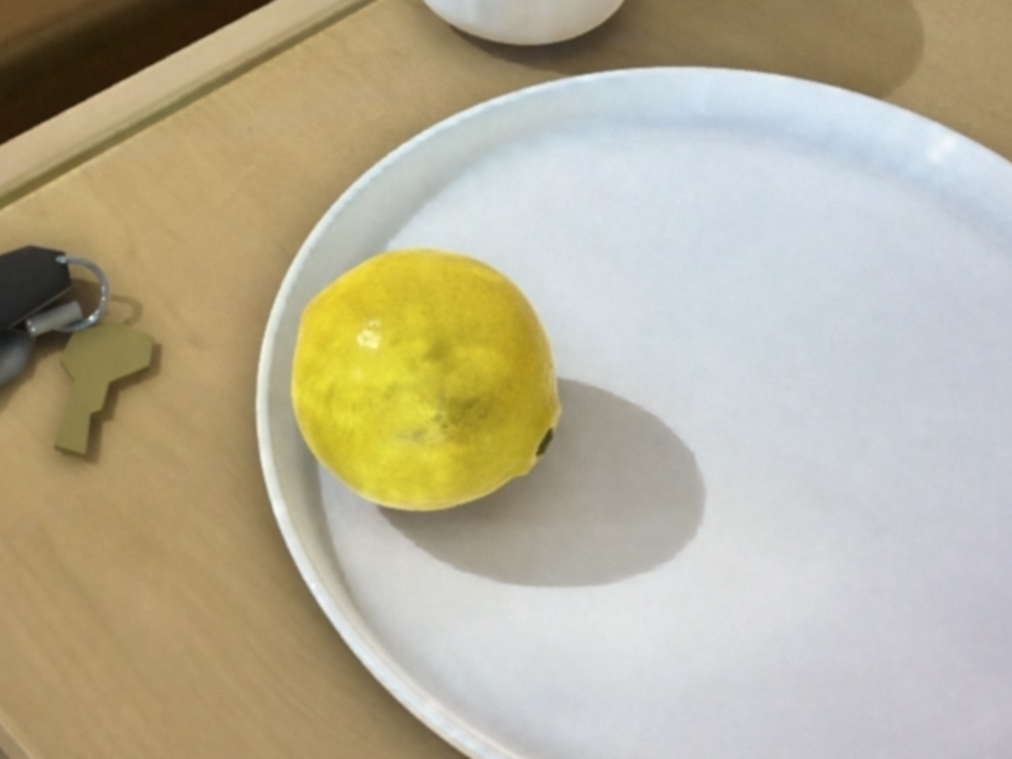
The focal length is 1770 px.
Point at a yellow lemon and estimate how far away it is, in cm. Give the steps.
Location: (410, 346)
Edge pixels: (404, 248), (441, 508)
Span in pixels = √((441 − 404)² + (508 − 248)²) = 263 px
Physical span ≈ 6.7 cm
Depth = focal length × physical span ÷ span in pixels = 1770 × 6.7 ÷ 263 = 45.1 cm
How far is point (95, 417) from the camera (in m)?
0.495
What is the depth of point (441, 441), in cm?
43.1
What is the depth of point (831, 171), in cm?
57.3
